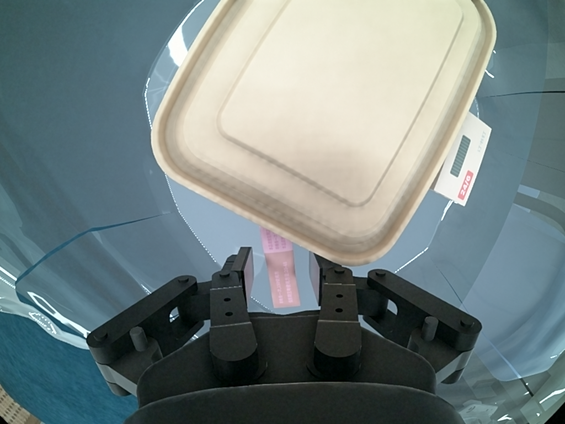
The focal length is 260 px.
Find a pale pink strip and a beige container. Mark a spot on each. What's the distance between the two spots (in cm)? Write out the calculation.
Pale pink strip: pixel (281, 298), depth ≈ 16.7 cm
Beige container: pixel (313, 92), depth ≈ 9.1 cm
Difference across the image ≈ 10.3 cm
Depth difference = 16.7 − 9.1 = 7.6 cm
Straight-line distance = √(difference across the image² + depth difference²) = √(10.3² + 7.6²) = 12.8 cm
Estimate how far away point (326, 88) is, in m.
0.091
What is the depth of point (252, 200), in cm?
11.7
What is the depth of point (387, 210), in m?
0.109
